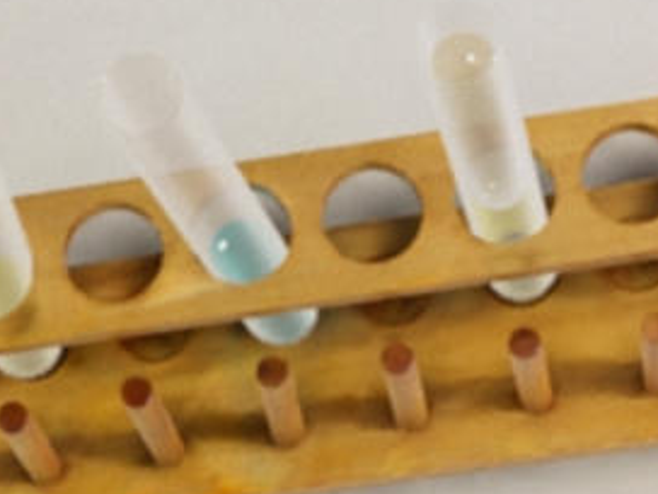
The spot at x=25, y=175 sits 100.8 cm from the camera.
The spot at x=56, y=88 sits 101.2 cm from the camera.
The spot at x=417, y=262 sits 90.8 cm from the camera.
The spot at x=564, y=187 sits 90.9 cm from the camera.
